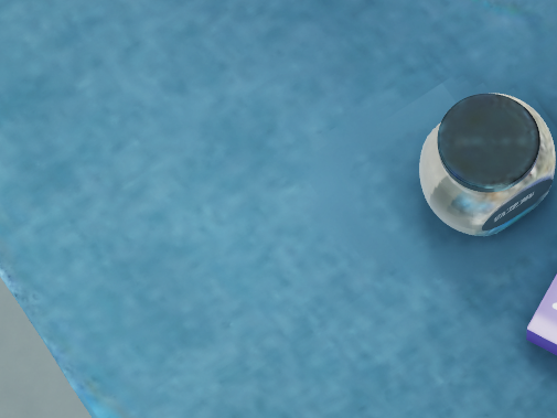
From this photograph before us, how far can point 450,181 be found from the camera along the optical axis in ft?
4.627

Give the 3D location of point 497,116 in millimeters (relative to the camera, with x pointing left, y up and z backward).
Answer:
(-147, 62, -1400)

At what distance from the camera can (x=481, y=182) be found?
1.389 meters

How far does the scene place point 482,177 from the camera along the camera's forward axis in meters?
1.390

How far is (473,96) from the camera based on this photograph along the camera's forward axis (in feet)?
4.609

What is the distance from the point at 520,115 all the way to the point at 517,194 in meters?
0.057

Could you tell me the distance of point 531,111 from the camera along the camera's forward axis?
142.4cm

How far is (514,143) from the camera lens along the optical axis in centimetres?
139.4

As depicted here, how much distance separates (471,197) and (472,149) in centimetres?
3.5

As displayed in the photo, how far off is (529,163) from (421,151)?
8.9 centimetres

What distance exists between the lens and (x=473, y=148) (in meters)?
1.395

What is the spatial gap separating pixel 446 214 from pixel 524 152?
0.249 feet

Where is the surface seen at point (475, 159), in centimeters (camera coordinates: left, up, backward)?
(-13.2, 3.3, -139.3)

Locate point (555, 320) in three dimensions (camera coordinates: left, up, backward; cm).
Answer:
(-18.7, -7.5, -141.4)

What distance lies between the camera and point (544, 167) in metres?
1.415

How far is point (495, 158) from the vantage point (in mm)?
1393

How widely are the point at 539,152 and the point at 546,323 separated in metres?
0.116

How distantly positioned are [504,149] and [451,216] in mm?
67
